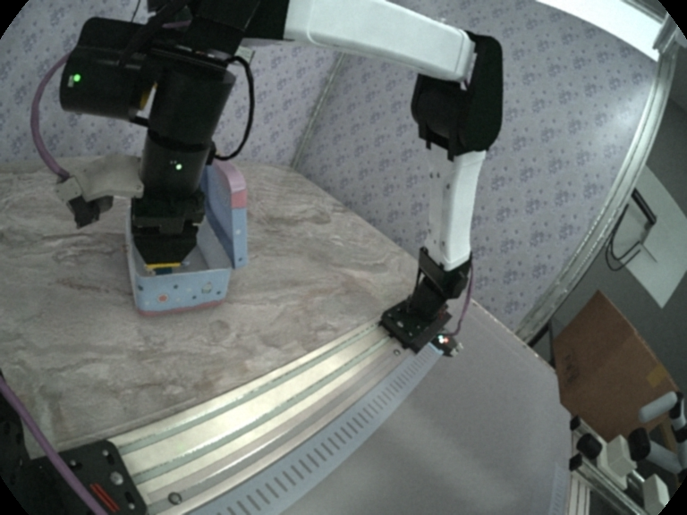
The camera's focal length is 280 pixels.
(1) Does the spot at [238, 257] appear deeper in the image than the spot at [182, 371]? Yes or no?
Solution: Yes
(2) Which has more distance from the camera: the spot at [215, 417] or the spot at [106, 62]?
Solution: The spot at [215, 417]
(3) Is the spot at [208, 128] nearer than 30 cm to the camera or not? Yes or no?
Solution: Yes
(4) camera to the spot at [505, 242] distance pls
Use centimetres.
Solution: 67.0 cm
(5) From this vantage point, how far off is the spot at [504, 75] (centimetres)?
Solution: 57.9 cm
(6) how far between the spot at [106, 62] and the spot at [238, 257]
Use centimetres.
Solution: 25.5 cm
(7) How far off is the spot at [208, 128] from the spot at [504, 75] (centimetres)?
Solution: 80.2 cm
